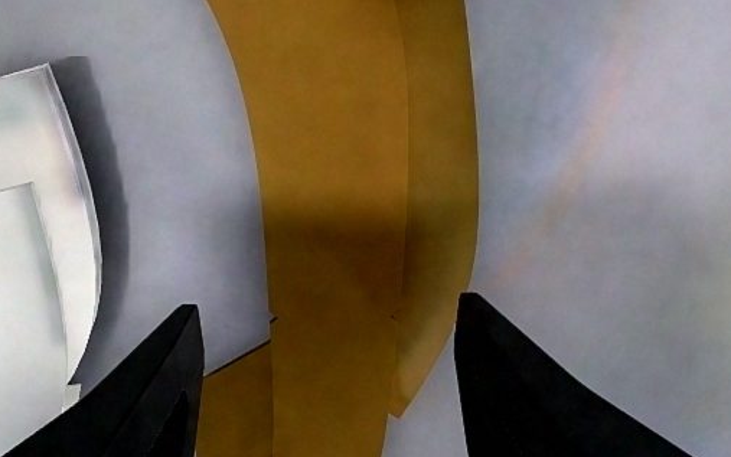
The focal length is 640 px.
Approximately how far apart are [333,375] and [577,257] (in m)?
0.060

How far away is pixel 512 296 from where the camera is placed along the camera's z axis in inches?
5.78

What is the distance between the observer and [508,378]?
8.8 cm

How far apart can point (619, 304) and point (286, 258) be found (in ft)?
0.248

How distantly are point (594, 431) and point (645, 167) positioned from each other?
2.88 inches

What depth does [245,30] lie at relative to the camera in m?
0.103

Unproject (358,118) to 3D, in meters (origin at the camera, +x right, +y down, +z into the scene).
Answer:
(-0.002, -0.020, 0.114)

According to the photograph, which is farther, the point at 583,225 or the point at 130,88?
the point at 583,225

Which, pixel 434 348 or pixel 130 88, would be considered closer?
pixel 130 88

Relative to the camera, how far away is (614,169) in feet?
0.426

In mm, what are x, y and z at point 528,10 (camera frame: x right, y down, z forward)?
(28, -38, 109)

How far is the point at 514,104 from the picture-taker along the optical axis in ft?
0.392

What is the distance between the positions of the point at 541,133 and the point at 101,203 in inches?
3.44

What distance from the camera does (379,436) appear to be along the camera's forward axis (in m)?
0.165

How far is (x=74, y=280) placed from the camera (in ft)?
0.392

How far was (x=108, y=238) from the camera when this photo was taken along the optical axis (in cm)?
13.0
